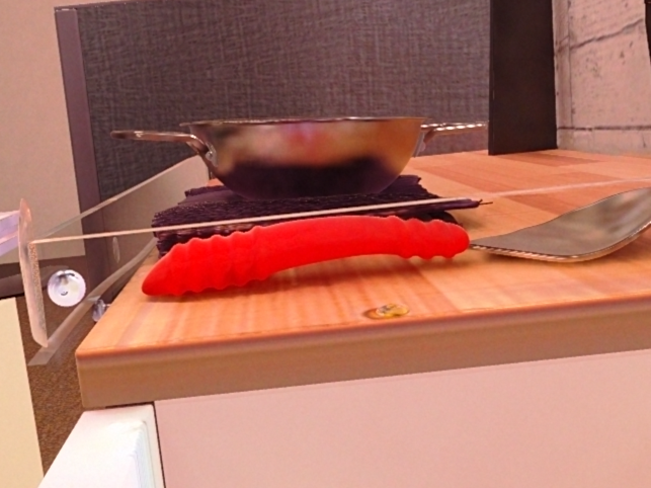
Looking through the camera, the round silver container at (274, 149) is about 22cm away.
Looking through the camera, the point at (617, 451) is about 14cm away.
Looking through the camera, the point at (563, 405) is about 14cm away.
